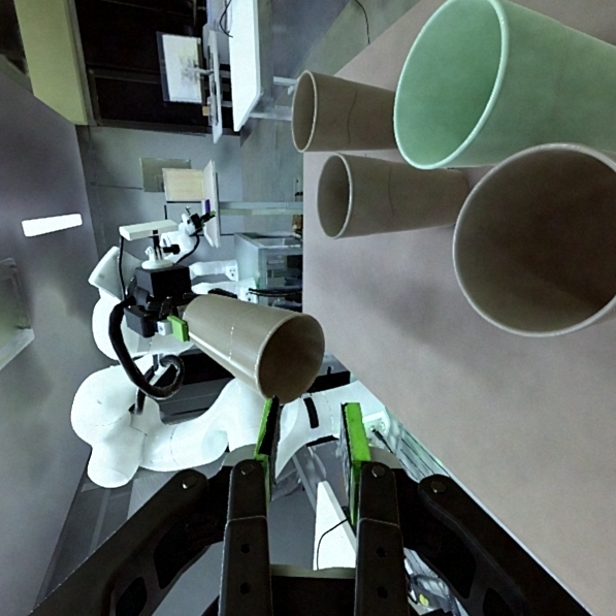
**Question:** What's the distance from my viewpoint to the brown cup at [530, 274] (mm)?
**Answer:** Maybe 209 mm.

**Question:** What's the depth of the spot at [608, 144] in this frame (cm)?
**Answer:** Roughly 22.7 cm from the viewpoint.

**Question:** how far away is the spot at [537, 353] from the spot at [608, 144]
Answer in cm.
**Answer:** Just about 18.4 cm.

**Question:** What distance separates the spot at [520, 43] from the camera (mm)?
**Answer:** It's about 157 mm away.

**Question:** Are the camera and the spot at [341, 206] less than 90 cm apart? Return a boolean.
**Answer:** True

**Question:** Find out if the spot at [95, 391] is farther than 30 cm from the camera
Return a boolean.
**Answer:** True

